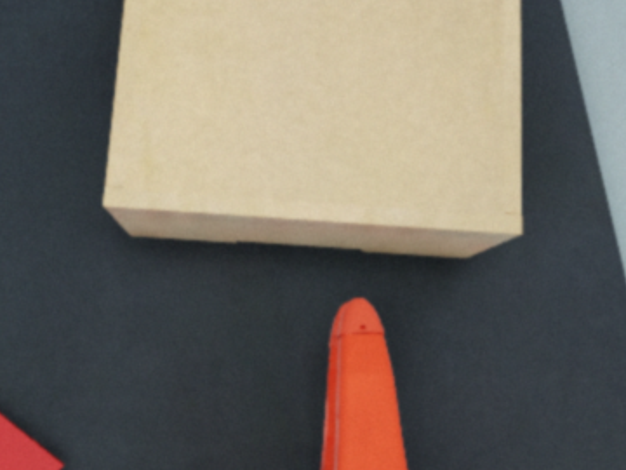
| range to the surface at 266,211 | 0.267 m |
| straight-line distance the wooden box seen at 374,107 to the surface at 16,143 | 0.141 m |
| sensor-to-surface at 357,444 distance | 0.243 m |
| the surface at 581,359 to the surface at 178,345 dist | 0.145 m |
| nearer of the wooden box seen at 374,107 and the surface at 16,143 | the wooden box seen at 374,107 |
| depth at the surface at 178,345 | 0.324 m |
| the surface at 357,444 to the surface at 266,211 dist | 0.071 m |
